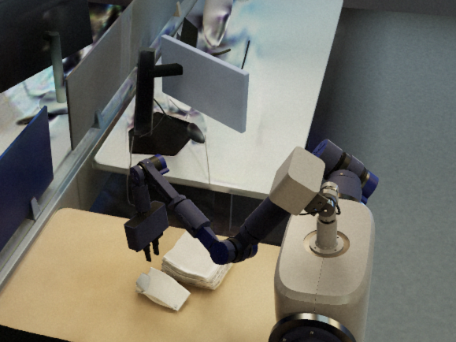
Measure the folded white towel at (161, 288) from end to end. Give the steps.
Physical size ≈ 16.1 cm
Opposite edges: (139, 276), (185, 301)
Size in pixels = √((185 - 139)² + (301 - 276)²) = 52 px
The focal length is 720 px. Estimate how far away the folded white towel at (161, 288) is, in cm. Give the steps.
Distance = focal length · physical size / size in pixels = 720 · 16.1 / 52 = 222.9 cm
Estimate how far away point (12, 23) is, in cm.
284.7
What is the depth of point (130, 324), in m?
2.133
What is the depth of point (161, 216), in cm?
216.3
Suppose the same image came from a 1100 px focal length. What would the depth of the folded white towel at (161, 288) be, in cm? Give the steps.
Distance = focal length · physical size / size in pixels = 1100 · 16.1 / 52 = 340.6 cm
